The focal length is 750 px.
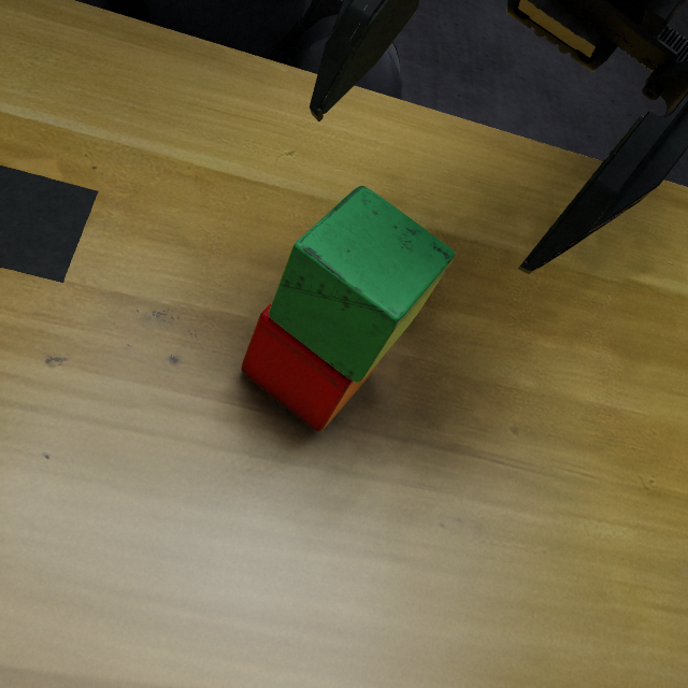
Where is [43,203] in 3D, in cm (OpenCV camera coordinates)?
(-12.3, -5.7, 30.7)

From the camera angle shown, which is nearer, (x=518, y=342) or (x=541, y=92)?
(x=518, y=342)

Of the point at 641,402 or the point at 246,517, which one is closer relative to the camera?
the point at 246,517

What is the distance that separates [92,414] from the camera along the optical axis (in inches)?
10.43

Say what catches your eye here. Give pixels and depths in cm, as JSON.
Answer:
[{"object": "green block", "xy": [391, 269], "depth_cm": 23.3}, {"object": "red block", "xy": [310, 382], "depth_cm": 26.7}]

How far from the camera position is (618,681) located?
0.884ft

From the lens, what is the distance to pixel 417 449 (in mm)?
297

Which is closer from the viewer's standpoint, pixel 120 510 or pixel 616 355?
pixel 120 510

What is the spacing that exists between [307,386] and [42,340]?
0.099 m

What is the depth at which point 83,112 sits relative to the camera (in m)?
0.341

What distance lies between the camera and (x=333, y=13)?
58.5 cm

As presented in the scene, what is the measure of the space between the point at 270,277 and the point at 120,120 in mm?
105

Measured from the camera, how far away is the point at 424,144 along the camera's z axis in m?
0.401

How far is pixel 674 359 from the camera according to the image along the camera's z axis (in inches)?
14.50

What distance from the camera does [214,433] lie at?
27.5 cm

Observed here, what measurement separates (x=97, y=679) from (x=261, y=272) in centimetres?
16.8

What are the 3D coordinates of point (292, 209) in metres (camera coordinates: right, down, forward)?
(-0.024, -0.062, 0.347)
